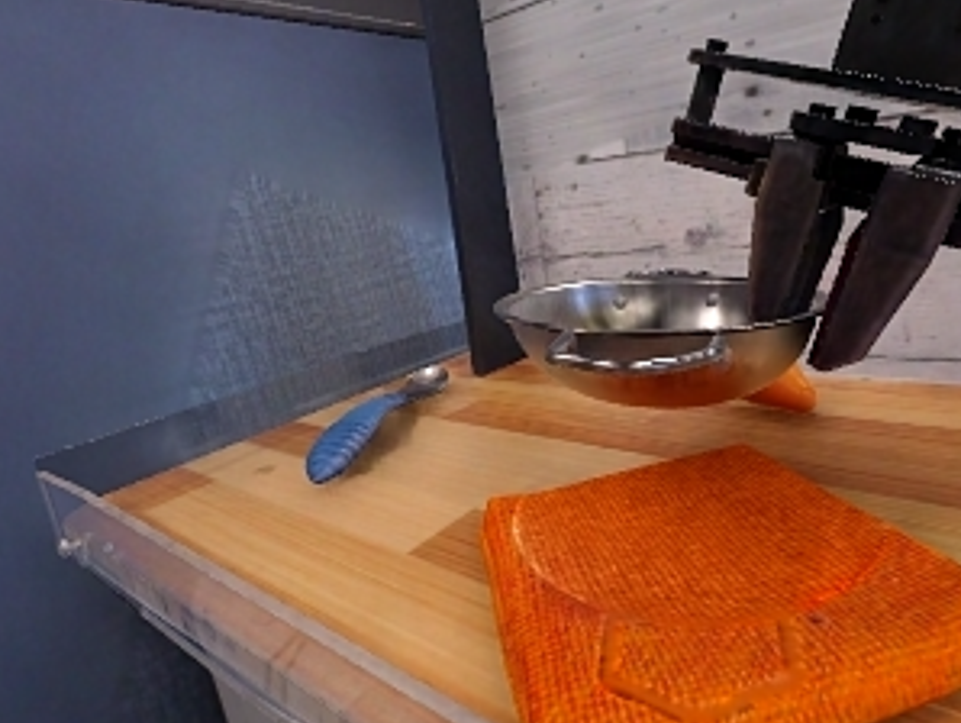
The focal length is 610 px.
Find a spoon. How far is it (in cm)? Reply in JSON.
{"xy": [324, 456], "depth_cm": 25.4}
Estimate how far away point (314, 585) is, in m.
0.18
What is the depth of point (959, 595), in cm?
12.9
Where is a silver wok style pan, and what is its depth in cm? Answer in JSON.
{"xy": [682, 311], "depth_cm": 22.3}
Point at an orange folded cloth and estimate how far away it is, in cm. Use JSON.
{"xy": [636, 621], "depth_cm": 13.5}
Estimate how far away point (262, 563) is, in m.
0.20
